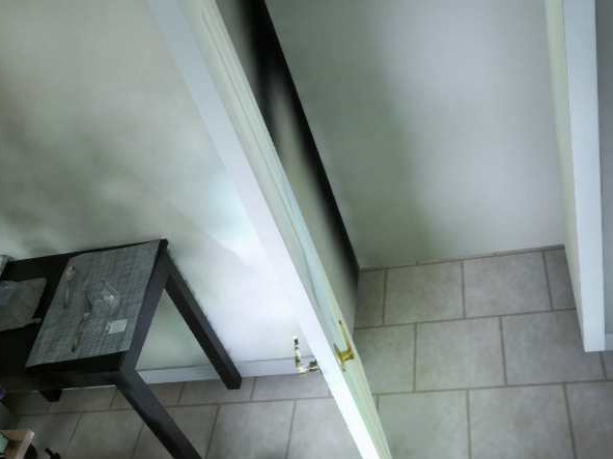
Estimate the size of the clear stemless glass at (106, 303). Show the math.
True span: about 12.0 cm
Edge pixels: (87, 285), (117, 314)
Span in the image = sqrt((117 - 87)^2 + (314 - 285)^2) = 42 px
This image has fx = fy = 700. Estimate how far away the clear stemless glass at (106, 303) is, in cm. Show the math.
Distance = focal length * true span / span in the image = 700 * 12.0 / 42 = 200.0 cm
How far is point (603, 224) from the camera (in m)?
1.943
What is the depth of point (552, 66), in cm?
207.7
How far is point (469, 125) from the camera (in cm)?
237.1
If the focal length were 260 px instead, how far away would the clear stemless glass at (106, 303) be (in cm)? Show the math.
Distance = focal length * true span / span in the image = 260 * 12.0 / 42 = 74.3 cm
